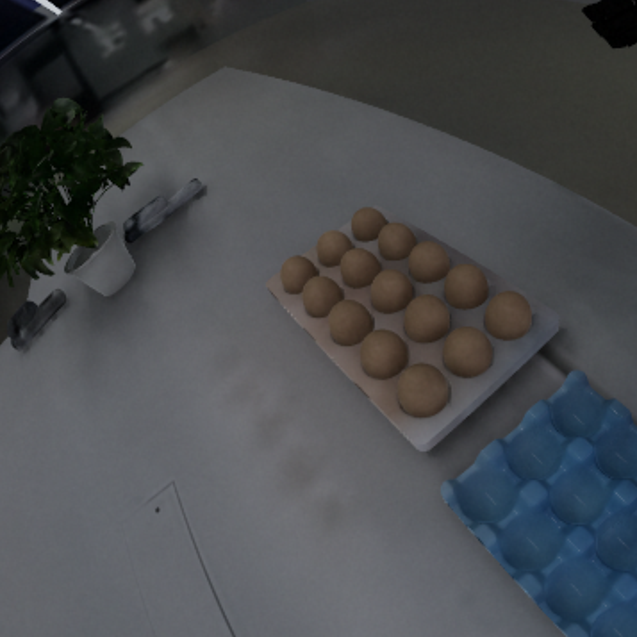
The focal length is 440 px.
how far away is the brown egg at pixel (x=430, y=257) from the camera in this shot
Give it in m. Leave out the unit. 0.406
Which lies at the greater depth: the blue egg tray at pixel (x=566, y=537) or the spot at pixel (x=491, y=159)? spot at pixel (x=491, y=159)
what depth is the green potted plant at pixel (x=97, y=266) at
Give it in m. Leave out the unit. 0.671
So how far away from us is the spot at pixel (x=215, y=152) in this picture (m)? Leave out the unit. 0.976
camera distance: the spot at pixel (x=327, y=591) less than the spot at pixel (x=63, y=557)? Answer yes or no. Yes.
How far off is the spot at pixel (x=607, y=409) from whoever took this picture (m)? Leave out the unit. 0.265
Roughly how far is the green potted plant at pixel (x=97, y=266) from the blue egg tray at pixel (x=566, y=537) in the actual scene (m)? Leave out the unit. 0.730
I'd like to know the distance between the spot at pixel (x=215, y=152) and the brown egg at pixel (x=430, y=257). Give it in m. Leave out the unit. 0.751
